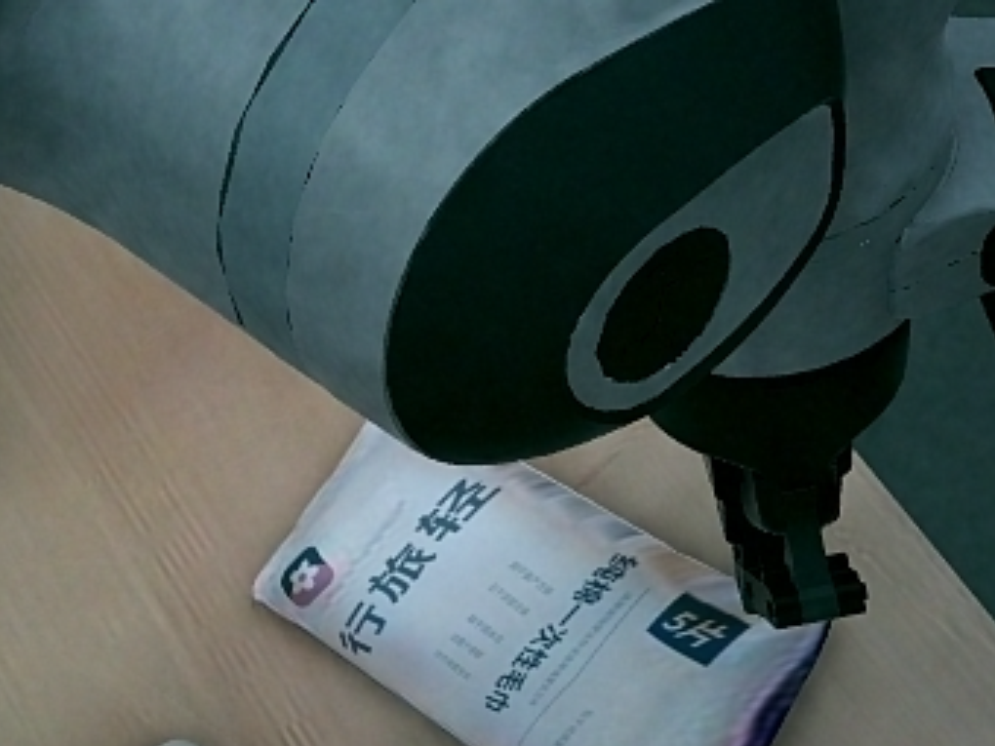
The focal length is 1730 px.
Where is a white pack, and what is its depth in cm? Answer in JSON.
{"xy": [481, 645], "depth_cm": 60.5}
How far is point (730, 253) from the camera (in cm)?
31.4
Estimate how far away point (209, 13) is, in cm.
31.8
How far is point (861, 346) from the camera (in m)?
0.411
